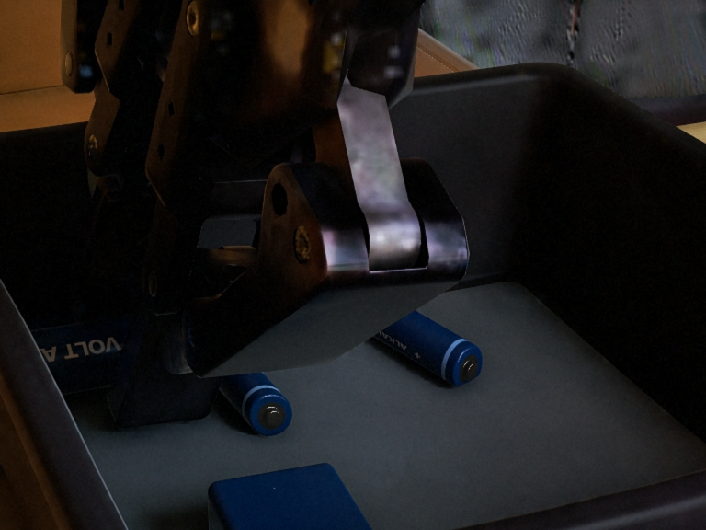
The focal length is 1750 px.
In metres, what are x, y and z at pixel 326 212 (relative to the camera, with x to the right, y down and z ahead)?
(-0.004, -0.008, 0.267)

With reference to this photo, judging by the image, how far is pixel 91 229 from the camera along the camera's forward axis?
358 millimetres

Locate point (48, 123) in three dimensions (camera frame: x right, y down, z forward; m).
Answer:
(-0.089, -0.041, 0.512)

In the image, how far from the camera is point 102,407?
36.5cm

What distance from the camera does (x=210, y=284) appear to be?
1.030 feet

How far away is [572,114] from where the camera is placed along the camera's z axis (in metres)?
0.414

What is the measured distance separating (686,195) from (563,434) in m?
0.059

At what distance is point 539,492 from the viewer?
1.142ft

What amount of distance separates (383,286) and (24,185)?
5.07 inches

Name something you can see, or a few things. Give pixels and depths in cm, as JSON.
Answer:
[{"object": "battery", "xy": [429, 337], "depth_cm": 38.4}]

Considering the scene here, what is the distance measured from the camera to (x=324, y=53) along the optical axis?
269mm

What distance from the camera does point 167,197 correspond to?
11.98 inches

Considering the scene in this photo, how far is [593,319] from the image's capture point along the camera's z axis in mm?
408

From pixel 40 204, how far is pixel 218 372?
0.089 m

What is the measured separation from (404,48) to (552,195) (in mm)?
153

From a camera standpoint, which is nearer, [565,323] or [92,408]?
[92,408]

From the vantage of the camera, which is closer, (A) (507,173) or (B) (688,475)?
(B) (688,475)

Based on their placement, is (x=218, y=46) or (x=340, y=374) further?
(x=340, y=374)
